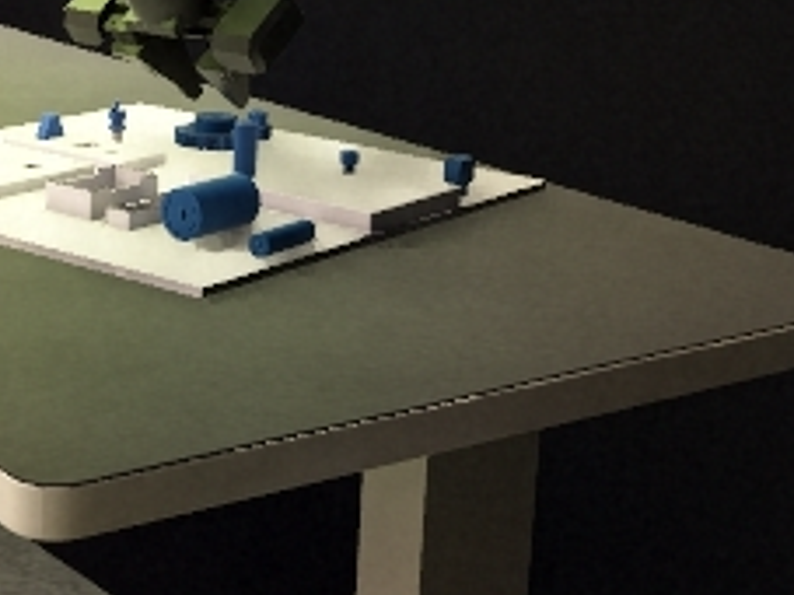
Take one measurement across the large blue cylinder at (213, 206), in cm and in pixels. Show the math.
Actual span: about 6.4 cm
Edges: (161, 219), (258, 196)
Span in the image = sqrt((258 - 161)^2 + (219 - 196)^2) = 100 px
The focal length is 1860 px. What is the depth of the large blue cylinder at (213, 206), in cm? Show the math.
Distance from the camera = focal length * actual span / span in the image = 1860 * 6.4 / 100 = 119.0 cm
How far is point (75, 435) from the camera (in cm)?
81.6
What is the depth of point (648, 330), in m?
0.99
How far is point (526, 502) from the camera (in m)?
1.01
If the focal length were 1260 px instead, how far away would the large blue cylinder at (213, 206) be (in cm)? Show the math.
Distance from the camera = focal length * actual span / span in the image = 1260 * 6.4 / 100 = 80.6 cm
